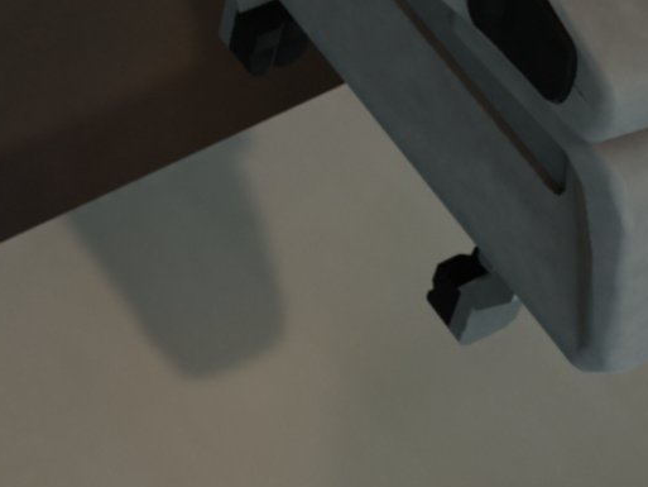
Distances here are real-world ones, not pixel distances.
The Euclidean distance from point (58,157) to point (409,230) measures 40 inches.
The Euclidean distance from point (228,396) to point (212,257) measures 2 inches.
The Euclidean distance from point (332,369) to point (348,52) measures 13 inches.
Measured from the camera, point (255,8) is 28 inches away.
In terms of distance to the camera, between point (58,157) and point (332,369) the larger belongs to point (58,157).
